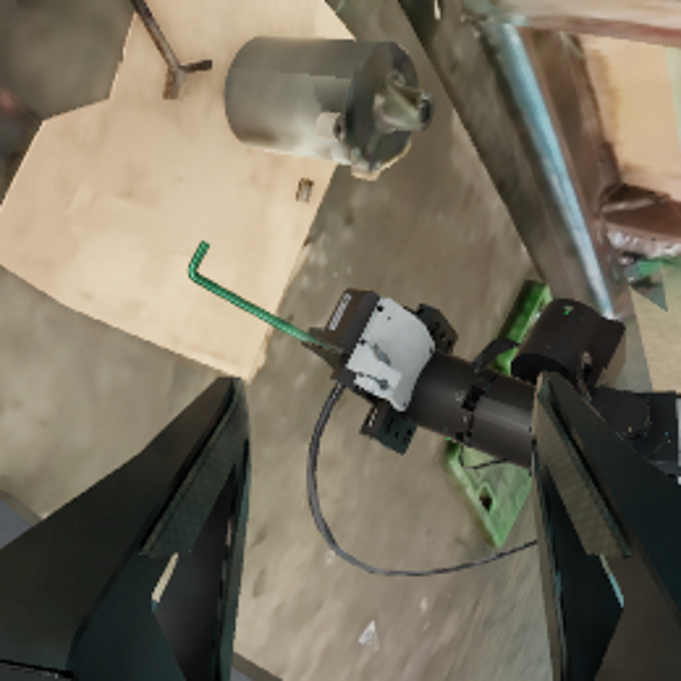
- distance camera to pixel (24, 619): 76mm
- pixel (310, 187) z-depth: 810mm
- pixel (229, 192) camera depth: 732mm
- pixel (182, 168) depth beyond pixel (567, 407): 551mm
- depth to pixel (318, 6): 755mm
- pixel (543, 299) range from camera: 1420mm
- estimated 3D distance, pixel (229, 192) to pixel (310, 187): 110mm
